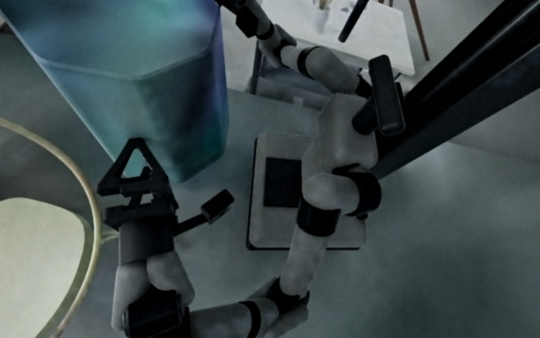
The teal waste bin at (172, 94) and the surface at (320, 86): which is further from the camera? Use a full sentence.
Seen from the camera, of the teal waste bin at (172, 94) and the surface at (320, 86) the further one is the surface at (320, 86).
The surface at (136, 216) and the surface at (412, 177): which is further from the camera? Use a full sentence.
Seen from the camera, of the surface at (136, 216) and the surface at (412, 177) the further one is the surface at (412, 177).
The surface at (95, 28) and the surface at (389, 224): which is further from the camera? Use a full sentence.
Seen from the camera, of the surface at (95, 28) and the surface at (389, 224) the further one is the surface at (389, 224).
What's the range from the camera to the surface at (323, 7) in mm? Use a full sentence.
The surface at (323, 7) lies at roughly 1029 millimeters from the camera.
